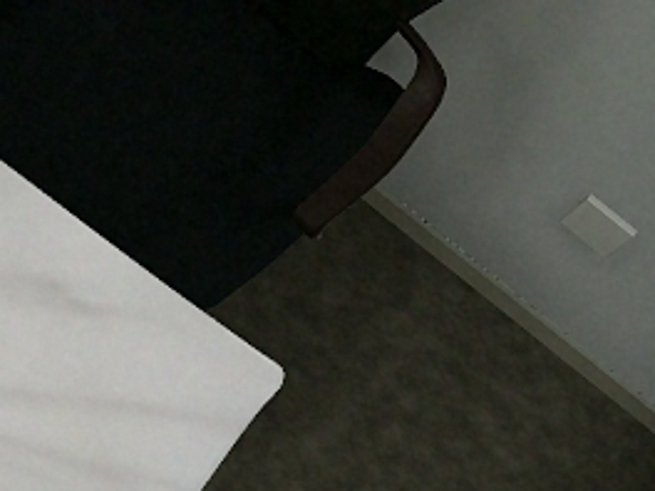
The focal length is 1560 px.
Q: From the camera's point of view, which is nearer: the spot at (142, 159) or the spot at (294, 365)?
A: spot at (142, 159)
Q: Please report the distance between the lens and the spot at (418, 474). Measure in m. Just the number.
A: 2.45
Q: Camera-wise, the spot at (413, 249) or the spot at (231, 415), which is closer?
A: spot at (231, 415)
